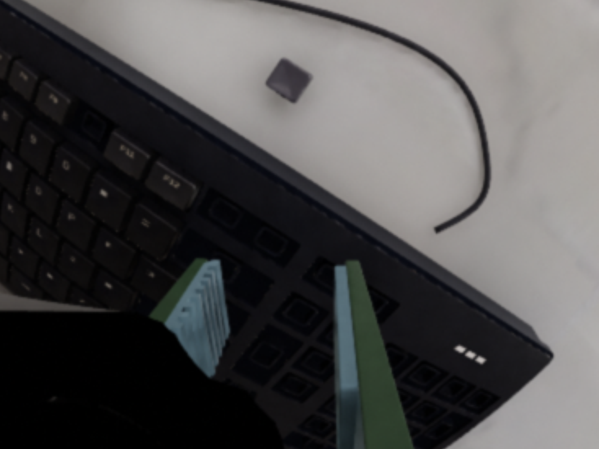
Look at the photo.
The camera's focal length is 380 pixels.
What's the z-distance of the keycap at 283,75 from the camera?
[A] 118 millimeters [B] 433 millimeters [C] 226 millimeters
[A] 118 millimeters
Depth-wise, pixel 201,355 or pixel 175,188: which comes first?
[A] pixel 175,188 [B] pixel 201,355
[B] pixel 201,355
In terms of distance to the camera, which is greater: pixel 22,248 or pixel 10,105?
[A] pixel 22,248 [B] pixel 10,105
[A] pixel 22,248
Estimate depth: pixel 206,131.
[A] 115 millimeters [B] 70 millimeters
[A] 115 millimeters
